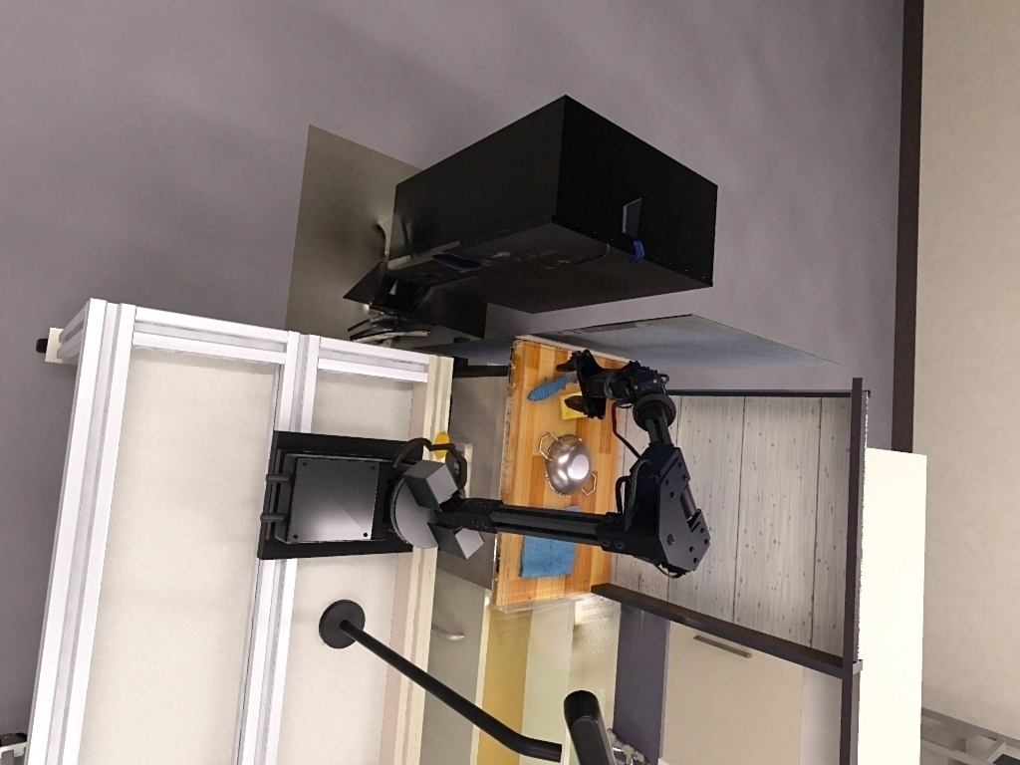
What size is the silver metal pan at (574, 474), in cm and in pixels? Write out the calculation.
Actual span: about 8.9 cm
Edges: (560, 436), (575, 491)
Span in pixels = sqrt((575 - 560)^2 + (491 - 436)^2) = 57 px
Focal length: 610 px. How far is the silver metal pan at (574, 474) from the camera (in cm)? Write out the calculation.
Distance = focal length * actual span / span in pixels = 610 * 8.9 / 57 = 95.2 cm
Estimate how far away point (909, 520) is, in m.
1.420
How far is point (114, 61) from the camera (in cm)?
101.2
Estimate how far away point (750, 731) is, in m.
1.350
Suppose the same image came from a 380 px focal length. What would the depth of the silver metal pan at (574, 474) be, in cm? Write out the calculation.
Distance = focal length * actual span / span in pixels = 380 * 8.9 / 57 = 59.3 cm
